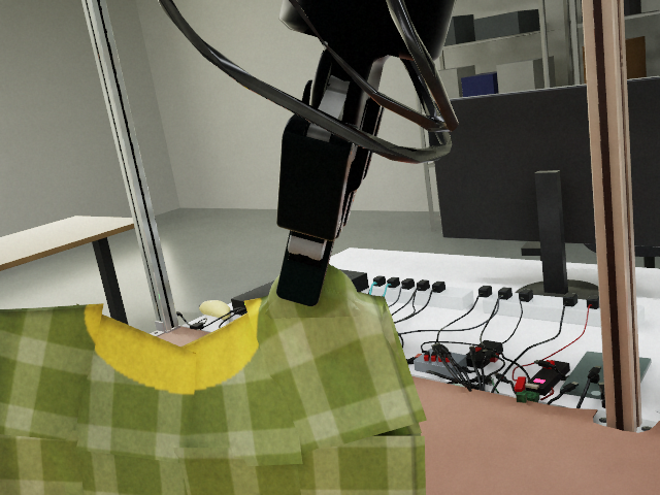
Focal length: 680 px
<question>Depth reading at pixel 485,444 (mm)?</question>
<answer>1041 mm.</answer>
<question>delta depth pixel 424,287 vs pixel 129,402 (mm)?</question>
<answer>1290 mm.</answer>
<question>Answer this for the image: pixel 657,352 closer to the camera than pixel 153,283? (yes/no)</question>
<answer>Yes.</answer>
<question>If I'm looking through this camera, how far away is pixel 108,396 (mm)?</question>
<answer>383 mm.</answer>
<question>For this image, determine the depth of pixel 318,103. (Unit: mm)</question>
<answer>281 mm.</answer>
<question>How far apart, point to point, are pixel 485,444 and pixel 153,283 (mm)?</question>
<answer>999 mm.</answer>
<question>How far does pixel 424,287 sit from pixel 108,396 (mm)?</question>
<answer>1337 mm.</answer>
